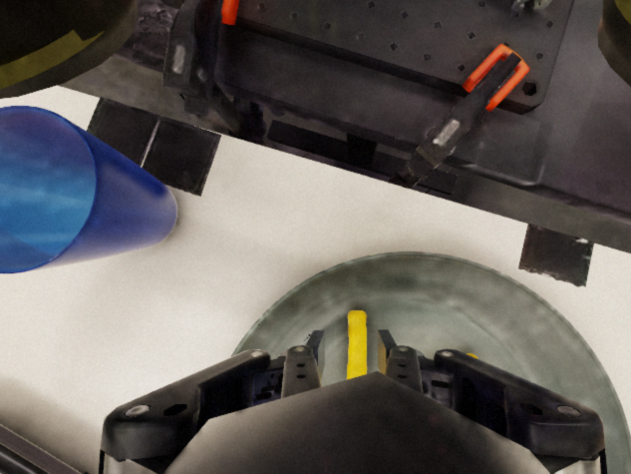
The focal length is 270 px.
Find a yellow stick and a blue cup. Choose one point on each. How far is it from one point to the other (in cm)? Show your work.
Yellow stick: at (357, 337), depth ~ 17.6 cm
Blue cup: at (20, 165), depth ~ 15.0 cm
Difference in the image plane ~ 21.4 cm
Depth difference = 17.6 - 15.0 = 2.6 cm
Straight-line distance = sqrt(difference in the image plane**2 + depth difference**2) = sqrt(21.4**2 + 2.6**2) = 21.6 cm
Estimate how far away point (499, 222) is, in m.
0.202
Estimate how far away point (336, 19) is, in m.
0.198
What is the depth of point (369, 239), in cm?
20.1
